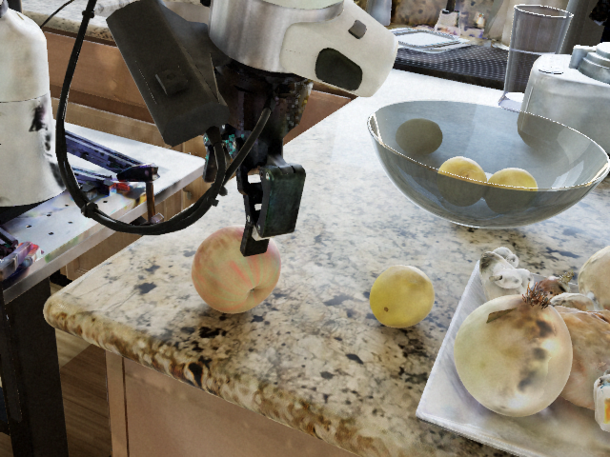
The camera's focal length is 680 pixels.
Input: Estimate the extra distance from the camera to the round yellow fruit at column 390, row 305 compared with the onion at column 518, row 364. Report lengths in centimetres. Format: JSON
Output: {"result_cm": 12.3}
Input: From this vantage point, how far off is the clear bowl at column 400, row 142, in centimetres? Format: JSON
Output: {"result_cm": 93.1}
Input: Please compute the straight-line distance between the onion at column 518, row 364 and point column 228, row 342. Report lengths in centimetres. Format: JSON
Output: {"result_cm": 25.0}
Input: Which sits further from the lens, point column 327, row 87 or point column 526, row 362? Format: JSON
Output: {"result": "point column 327, row 87"}
Input: From this vantage point, how far off is point column 197, row 18, in centimetres? Format: JSON
Output: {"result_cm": 208.4}
Input: Report the depth value at point column 421, row 16. Report lengths in centimetres. Format: JSON
Output: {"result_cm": 189.9}
Input: Report the depth value at point column 412, row 393. Report lengths in centimetres. Format: JSON
Output: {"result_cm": 56.8}
